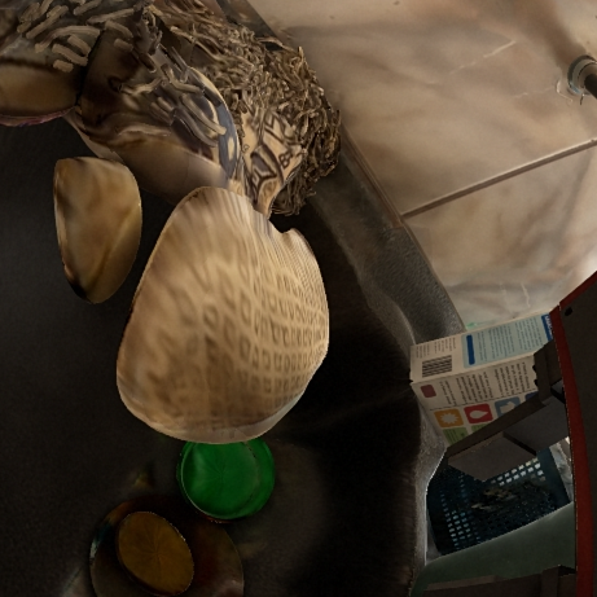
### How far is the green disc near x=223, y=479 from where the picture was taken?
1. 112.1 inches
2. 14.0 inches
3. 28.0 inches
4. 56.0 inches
2.

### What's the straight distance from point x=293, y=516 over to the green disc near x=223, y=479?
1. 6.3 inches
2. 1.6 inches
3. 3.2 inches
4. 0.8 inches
3.

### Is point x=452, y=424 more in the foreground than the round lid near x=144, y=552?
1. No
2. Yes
1.

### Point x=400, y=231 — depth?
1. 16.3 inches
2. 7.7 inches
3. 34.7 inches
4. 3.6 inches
1.

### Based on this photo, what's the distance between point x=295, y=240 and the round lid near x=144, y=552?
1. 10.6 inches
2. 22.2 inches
1.

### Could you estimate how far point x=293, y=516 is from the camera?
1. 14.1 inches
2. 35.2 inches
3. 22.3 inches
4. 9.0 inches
1.

